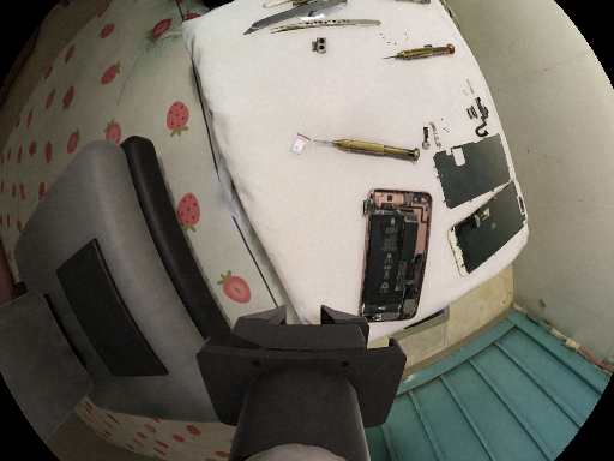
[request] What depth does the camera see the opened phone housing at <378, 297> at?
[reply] It's 25.8 centimetres away.
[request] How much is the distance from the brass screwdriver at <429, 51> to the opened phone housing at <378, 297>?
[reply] roughly 31.2 centimetres
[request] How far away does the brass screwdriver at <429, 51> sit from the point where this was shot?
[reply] The brass screwdriver at <429, 51> sits about 19.8 centimetres away.
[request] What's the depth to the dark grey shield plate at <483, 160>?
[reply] Roughly 23.1 centimetres from the viewpoint.
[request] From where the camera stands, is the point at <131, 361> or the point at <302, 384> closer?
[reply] Should be the point at <302, 384>.
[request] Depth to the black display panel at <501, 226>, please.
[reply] Approximately 24.3 centimetres.
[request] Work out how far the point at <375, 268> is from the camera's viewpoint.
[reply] Approximately 25.2 centimetres.
